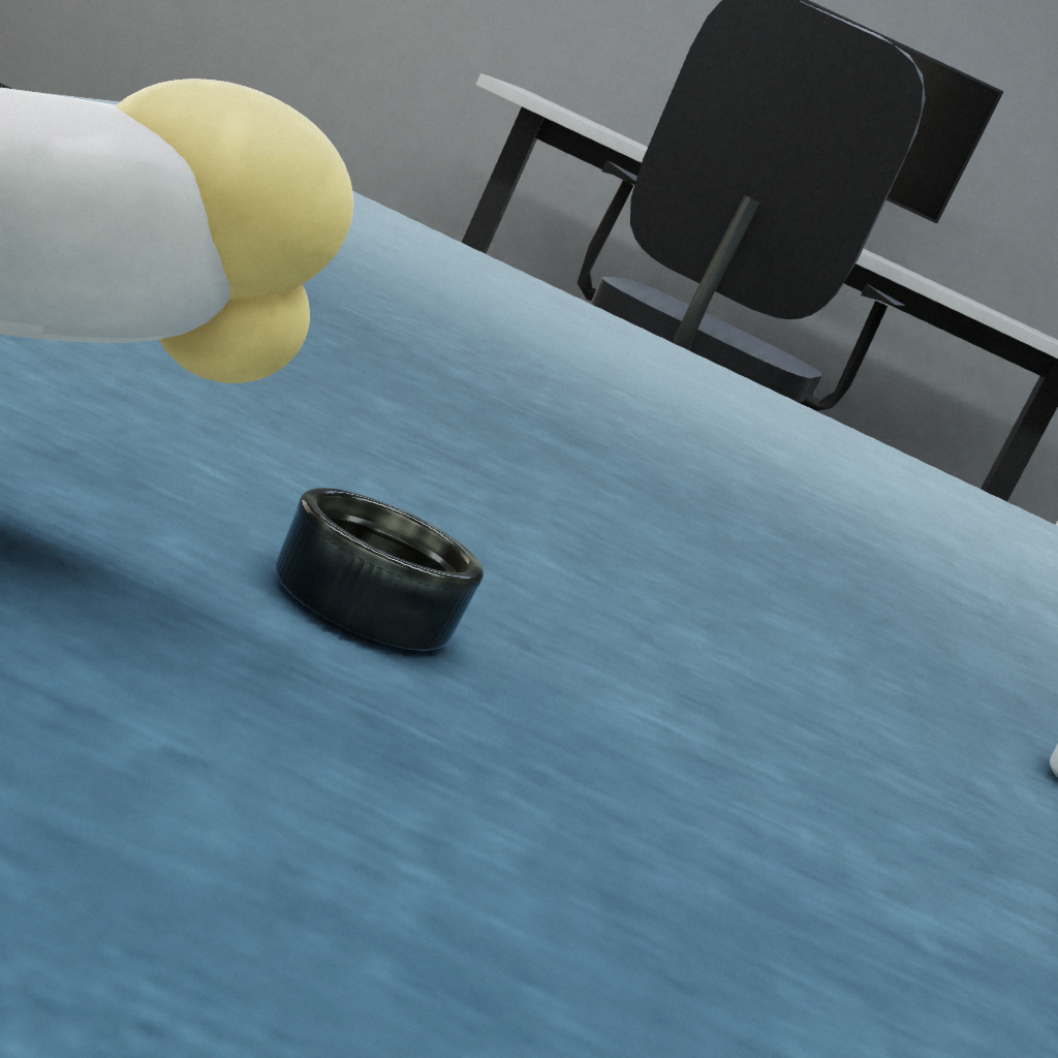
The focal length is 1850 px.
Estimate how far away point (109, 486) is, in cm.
26.3
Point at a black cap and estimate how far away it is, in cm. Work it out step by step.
Position in the image: (337, 568)
Edges: (289, 526), (463, 614)
Size in the image = √((463 − 289)² + (614 − 526)²) = 195 px
True size ≈ 2.7 cm
Depth = focal length × true size ÷ size in the image = 1850 × 2.7 ÷ 195 = 25.6 cm
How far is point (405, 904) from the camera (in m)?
0.181
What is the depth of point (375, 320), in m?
0.497
